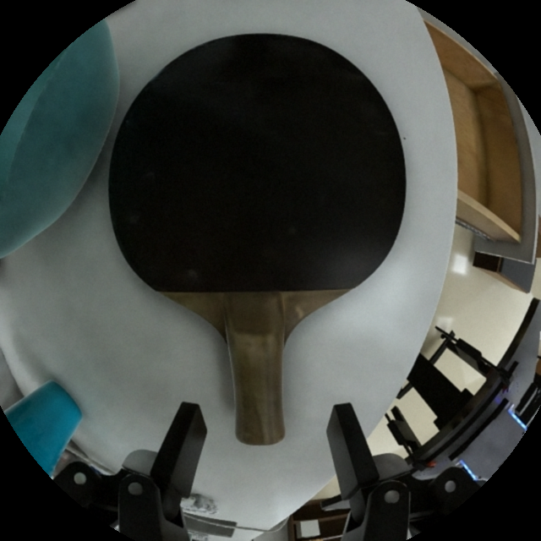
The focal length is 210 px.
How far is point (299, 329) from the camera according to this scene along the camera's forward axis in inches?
4.25

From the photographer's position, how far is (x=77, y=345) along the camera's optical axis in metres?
0.11

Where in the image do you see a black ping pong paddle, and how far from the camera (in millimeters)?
[272, 161], 80 millimeters

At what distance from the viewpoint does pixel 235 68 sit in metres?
0.07

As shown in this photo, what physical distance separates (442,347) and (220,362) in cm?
156.9

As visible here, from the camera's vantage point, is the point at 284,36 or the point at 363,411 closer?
the point at 284,36

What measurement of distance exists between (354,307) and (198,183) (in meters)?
0.10

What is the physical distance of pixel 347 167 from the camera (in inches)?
3.15

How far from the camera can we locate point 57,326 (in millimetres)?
109

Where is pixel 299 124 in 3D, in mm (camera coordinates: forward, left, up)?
(77, -13, 65)

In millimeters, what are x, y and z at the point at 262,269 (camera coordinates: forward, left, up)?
(86, 3, 1)

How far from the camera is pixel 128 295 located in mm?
103

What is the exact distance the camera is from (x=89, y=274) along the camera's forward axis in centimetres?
10.0

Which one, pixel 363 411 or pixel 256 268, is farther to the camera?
pixel 363 411

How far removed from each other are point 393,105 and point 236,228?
4.75 inches

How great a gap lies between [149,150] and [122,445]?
30.4cm

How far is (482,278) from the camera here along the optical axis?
1017 millimetres

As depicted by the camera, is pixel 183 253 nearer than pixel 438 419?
Yes
